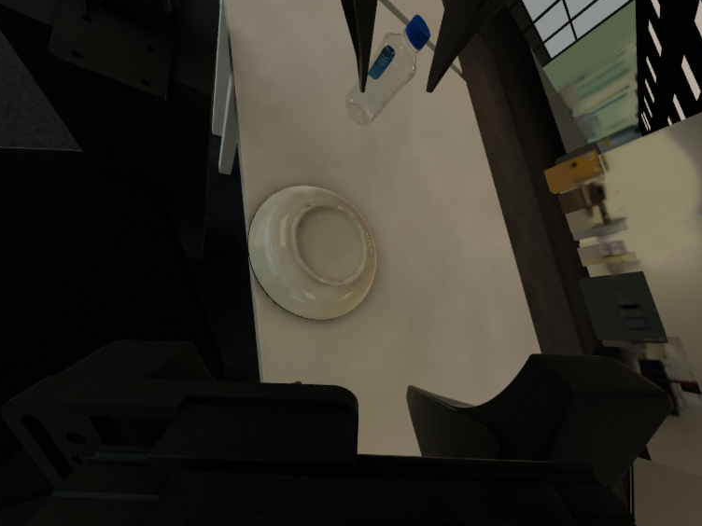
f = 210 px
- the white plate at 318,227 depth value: 0.260 m
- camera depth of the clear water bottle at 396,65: 0.300 m
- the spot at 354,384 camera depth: 0.274 m
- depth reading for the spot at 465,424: 0.073 m
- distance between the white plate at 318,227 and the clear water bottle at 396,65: 0.255 m
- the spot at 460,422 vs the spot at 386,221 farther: The spot at 386,221
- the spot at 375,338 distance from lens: 0.309 m
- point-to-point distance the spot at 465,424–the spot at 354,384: 0.227 m
